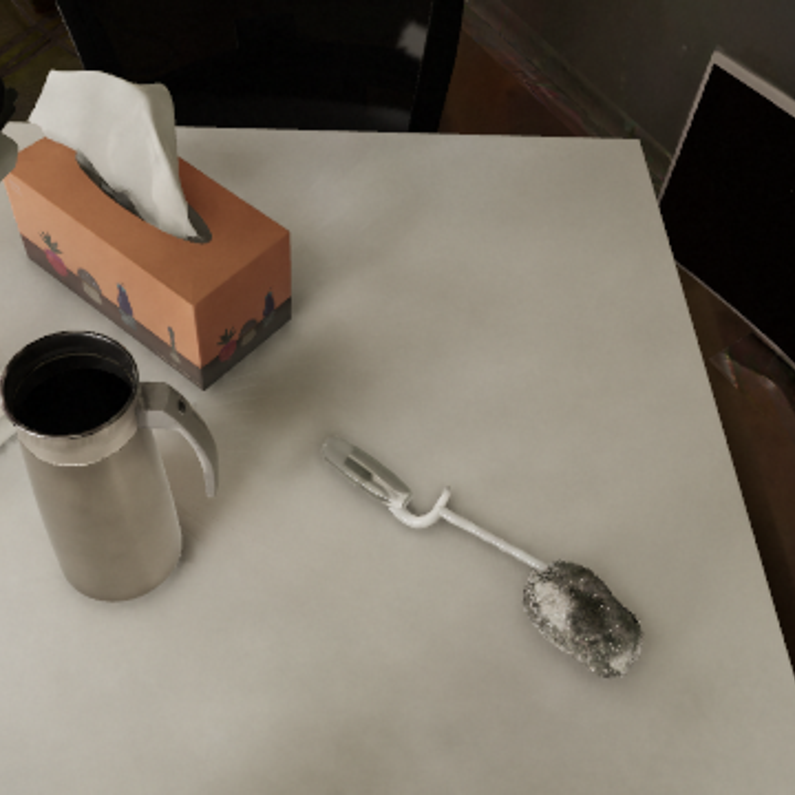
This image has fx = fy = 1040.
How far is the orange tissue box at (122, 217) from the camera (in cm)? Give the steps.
Actual size ≈ 26.9 cm
Endpoints: (28, 145), (275, 333)
Size in the image = sqrt((275 - 28)^2 + (333 - 145)^2) = 310 px
Depth = focal length * actual size / size in the image = 1040 * 26.9 / 310 = 90.2 cm
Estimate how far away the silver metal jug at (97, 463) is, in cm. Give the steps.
Actual size ≈ 12.2 cm
Endpoints: (32, 487), (207, 425)
Size in the image = sqrt((207 - 32)^2 + (487 - 425)^2) = 186 px
Depth = focal length * actual size / size in the image = 1040 * 12.2 / 186 = 68.2 cm
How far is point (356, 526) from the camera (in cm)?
87.8
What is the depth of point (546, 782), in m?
0.775
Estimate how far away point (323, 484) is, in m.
0.898
